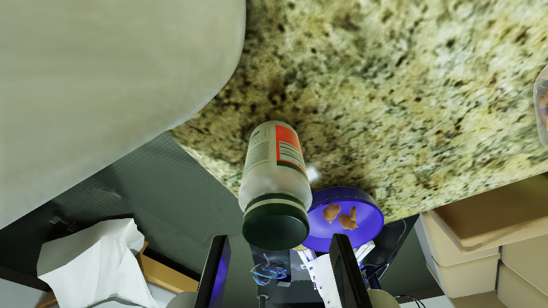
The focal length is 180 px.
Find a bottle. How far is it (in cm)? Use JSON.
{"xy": [277, 167], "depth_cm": 11.7}
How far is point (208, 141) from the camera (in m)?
0.193
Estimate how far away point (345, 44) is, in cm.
14.4
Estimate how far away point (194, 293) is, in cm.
8.0
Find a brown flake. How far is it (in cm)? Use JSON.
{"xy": [328, 214], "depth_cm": 23.2}
